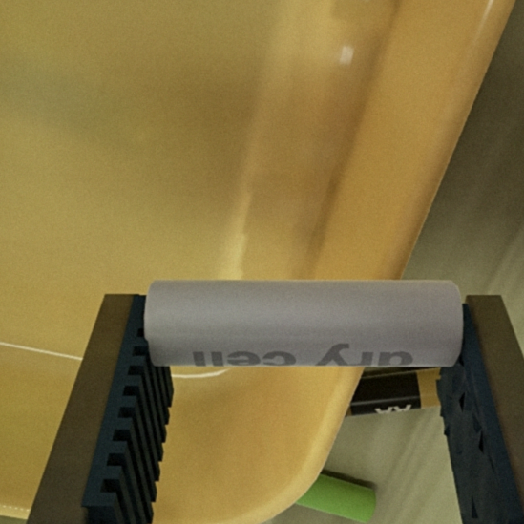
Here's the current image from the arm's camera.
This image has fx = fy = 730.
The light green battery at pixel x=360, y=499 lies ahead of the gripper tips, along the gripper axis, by 8.0cm.
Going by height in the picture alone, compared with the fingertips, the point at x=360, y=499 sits lower.
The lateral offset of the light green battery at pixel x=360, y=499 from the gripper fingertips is 2.6cm to the right.
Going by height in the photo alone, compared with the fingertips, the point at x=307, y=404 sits lower.
